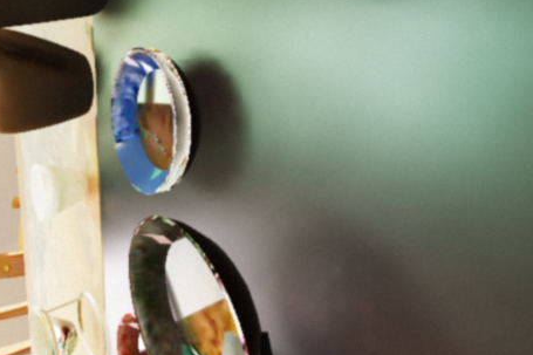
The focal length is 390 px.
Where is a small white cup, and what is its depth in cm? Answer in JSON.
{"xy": [43, 196], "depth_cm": 39.5}
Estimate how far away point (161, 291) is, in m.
0.18
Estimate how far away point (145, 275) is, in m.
0.18
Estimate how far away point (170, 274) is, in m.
0.17
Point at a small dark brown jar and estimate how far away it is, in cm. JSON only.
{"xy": [25, 90], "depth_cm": 30.7}
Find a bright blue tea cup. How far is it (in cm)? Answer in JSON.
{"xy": [137, 116], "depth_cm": 25.4}
